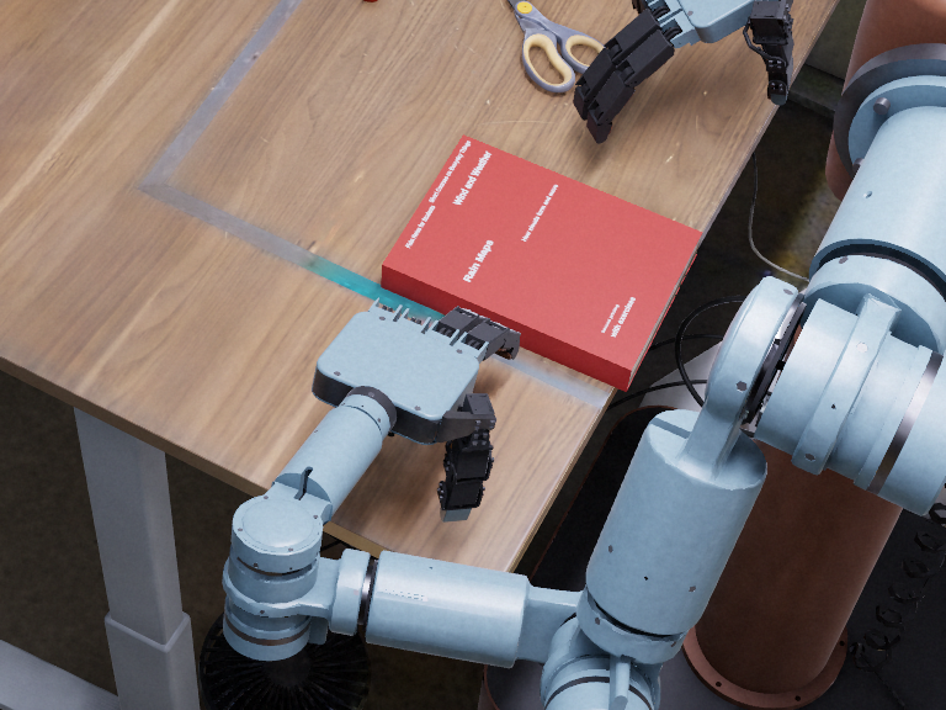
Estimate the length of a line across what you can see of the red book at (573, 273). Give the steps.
Physical size: about 24.0 cm
Edges: (418, 207), (666, 313)
Size in the image = sqrt((666 - 418)^2 + (313 - 207)^2) = 270 px
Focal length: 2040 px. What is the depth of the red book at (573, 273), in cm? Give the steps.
Distance from the camera = focal length * physical size / size in the image = 2040 * 24.0 / 270 = 181.3 cm
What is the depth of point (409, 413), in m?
1.52
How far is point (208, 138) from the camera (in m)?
1.88
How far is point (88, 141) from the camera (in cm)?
187.1
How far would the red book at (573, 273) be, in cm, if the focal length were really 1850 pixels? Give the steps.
Distance from the camera = focal length * physical size / size in the image = 1850 * 24.0 / 270 = 164.4 cm
